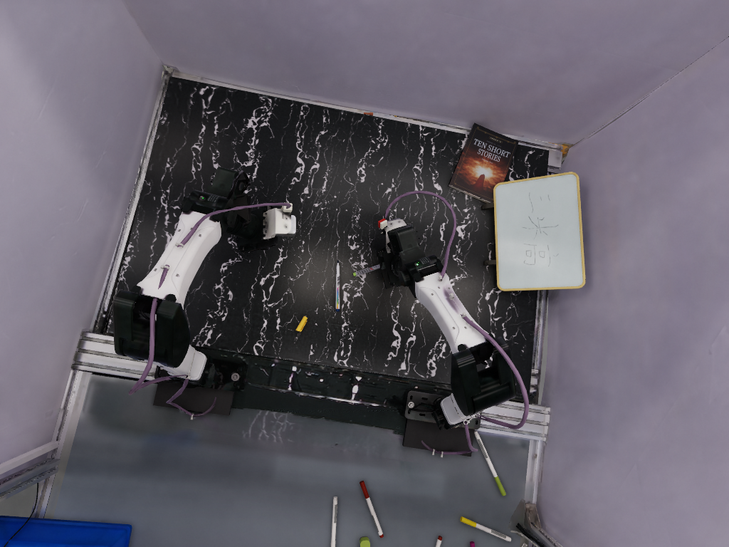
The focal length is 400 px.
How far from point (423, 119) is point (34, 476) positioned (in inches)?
50.53

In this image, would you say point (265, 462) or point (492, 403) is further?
point (265, 462)

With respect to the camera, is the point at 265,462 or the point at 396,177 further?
the point at 396,177

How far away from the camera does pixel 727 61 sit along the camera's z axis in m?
0.728

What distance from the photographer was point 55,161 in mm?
792

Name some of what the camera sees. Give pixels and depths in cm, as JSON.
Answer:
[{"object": "book", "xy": [473, 166], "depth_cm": 113.5}, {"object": "whiteboard", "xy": [525, 263], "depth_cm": 105.8}]

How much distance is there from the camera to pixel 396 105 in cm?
111.7

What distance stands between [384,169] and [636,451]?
0.866 meters

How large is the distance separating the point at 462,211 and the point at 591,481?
0.715 m

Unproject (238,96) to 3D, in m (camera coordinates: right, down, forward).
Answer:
(-0.346, -0.487, 1.101)

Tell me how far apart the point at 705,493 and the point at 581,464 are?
310 mm

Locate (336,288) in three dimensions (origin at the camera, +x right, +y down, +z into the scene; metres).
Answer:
(-0.074, 0.040, 1.052)

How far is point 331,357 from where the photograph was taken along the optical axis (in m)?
1.036

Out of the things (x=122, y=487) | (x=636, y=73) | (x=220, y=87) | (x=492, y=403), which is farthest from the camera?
(x=220, y=87)

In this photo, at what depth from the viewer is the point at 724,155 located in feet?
2.283

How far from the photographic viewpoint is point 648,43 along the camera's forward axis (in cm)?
79.1

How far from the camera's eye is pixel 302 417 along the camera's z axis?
100.8 centimetres

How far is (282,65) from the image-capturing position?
1.001 m
